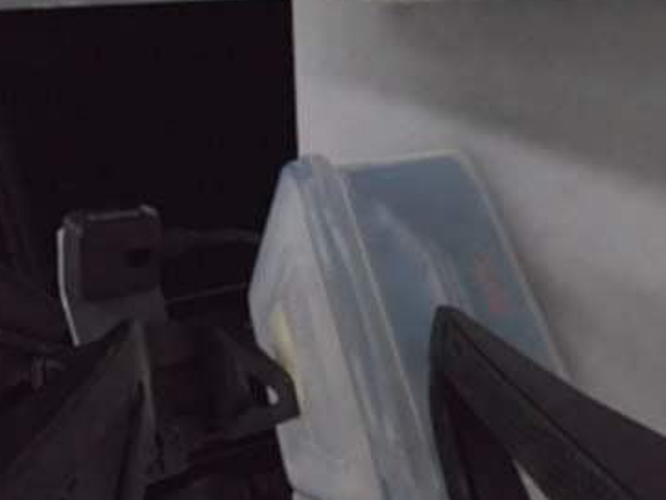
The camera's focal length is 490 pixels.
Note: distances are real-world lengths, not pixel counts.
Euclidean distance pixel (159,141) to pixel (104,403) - 108.5cm
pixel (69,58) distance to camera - 92.1cm
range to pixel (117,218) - 22.7cm
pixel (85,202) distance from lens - 108.1cm
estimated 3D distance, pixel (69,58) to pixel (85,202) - 32.3cm
